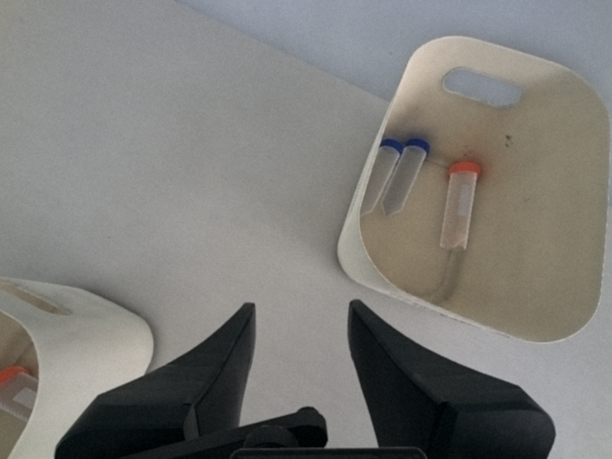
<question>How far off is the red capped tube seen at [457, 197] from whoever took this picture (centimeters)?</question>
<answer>Its depth is about 31.5 centimeters.</answer>
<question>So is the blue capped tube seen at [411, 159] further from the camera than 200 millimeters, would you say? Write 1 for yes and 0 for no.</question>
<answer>1</answer>
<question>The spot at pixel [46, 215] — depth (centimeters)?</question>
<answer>Roughly 30.9 centimeters from the viewpoint.</answer>
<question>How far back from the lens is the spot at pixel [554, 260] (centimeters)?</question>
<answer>Roughly 20.7 centimeters.</answer>
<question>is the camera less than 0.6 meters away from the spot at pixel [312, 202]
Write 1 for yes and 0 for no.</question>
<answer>1</answer>
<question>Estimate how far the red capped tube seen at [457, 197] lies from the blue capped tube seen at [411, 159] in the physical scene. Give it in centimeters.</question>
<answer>Somewhere around 7.6 centimeters.</answer>
